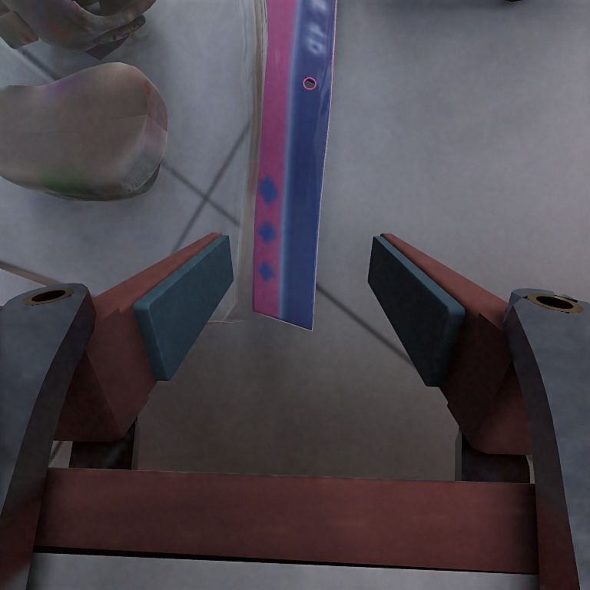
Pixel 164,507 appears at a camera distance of 0.8 inches.
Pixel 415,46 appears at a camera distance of 6.5 inches.
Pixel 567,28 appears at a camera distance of 6.0 inches.
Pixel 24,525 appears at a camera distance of 0.6 inches.
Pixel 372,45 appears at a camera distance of 6.7 inches.
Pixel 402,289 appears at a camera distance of 2.8 inches.
